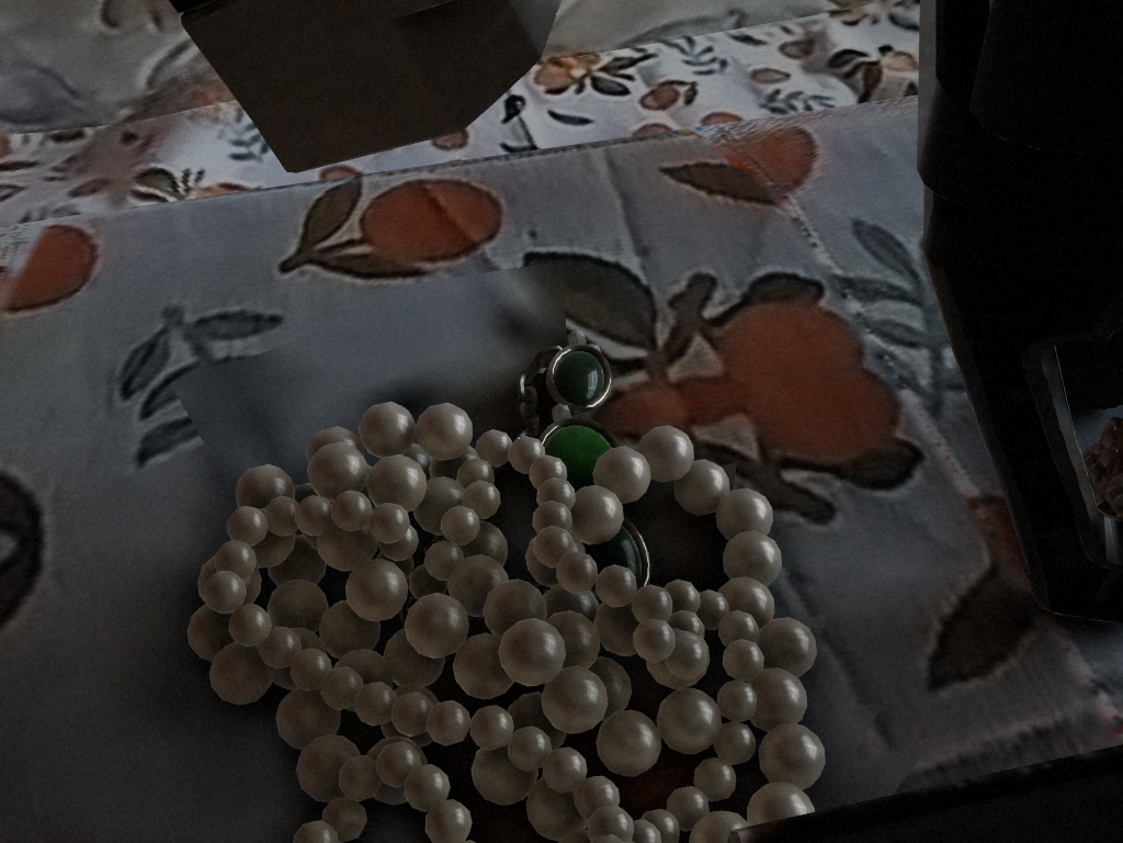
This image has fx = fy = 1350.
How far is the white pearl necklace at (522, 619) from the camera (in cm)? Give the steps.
True span ≈ 6.0 cm
Opposite edges: (289, 497), (755, 741)
Span in pixels = √((755 - 289)² + (741 - 497)²) = 526 px
Distance from the camera = focal length · true span / span in pixels = 1350 · 6.0 / 526 = 15.4 cm
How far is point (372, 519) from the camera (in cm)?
15.6
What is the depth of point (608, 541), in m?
0.167
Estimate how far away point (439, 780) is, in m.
0.139
